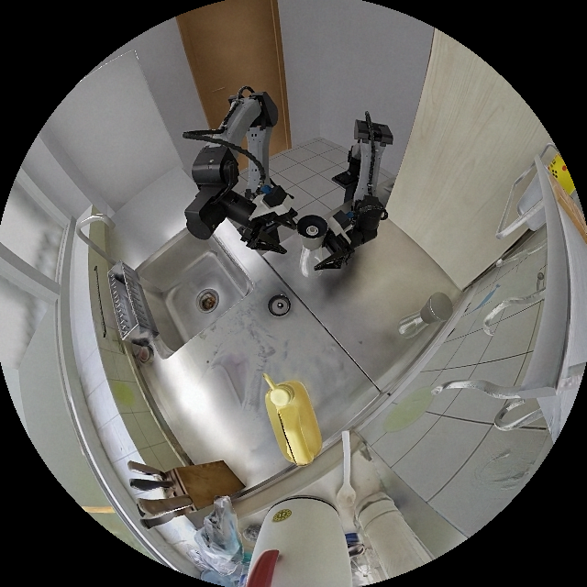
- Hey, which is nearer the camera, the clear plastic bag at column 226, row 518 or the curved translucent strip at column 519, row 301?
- the curved translucent strip
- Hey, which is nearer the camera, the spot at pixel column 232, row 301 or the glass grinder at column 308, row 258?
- the glass grinder at column 308, row 258
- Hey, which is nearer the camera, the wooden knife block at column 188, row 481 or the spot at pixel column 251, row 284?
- the wooden knife block at column 188, row 481
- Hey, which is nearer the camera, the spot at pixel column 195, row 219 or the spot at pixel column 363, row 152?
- the spot at pixel column 195, row 219
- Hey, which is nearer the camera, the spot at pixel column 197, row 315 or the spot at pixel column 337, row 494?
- the spot at pixel column 337, row 494
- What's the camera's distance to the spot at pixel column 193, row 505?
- 20.4 cm
